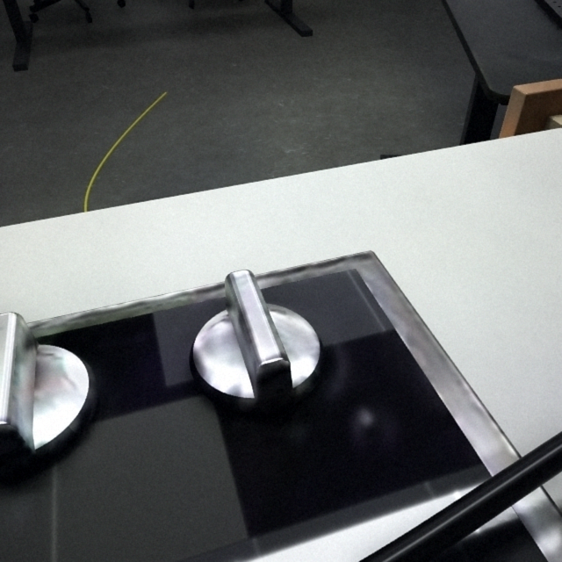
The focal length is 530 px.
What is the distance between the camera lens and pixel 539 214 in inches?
9.47

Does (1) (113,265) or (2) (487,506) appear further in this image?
(1) (113,265)

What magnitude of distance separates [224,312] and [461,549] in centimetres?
9.8

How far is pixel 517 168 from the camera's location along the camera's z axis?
0.890 ft

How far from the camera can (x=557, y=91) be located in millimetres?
435

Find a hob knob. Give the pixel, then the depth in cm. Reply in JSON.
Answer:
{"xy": [257, 370], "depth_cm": 14.5}

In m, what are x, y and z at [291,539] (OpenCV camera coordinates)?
(0.003, 0.064, 0.131)

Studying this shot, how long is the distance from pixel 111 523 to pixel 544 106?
0.454 m

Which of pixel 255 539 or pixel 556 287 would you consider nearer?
pixel 255 539

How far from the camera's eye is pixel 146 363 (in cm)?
17.3

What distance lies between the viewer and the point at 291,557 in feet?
0.420

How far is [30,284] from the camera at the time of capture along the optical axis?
0.211m

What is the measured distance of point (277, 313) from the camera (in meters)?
0.178

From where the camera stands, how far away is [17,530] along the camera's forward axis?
13.4cm

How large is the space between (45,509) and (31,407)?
0.028 meters

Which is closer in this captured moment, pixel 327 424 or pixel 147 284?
pixel 327 424

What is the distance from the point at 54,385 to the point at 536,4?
39.92 inches

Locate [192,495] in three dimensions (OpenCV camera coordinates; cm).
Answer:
(-2.3, 5.7, 14.0)
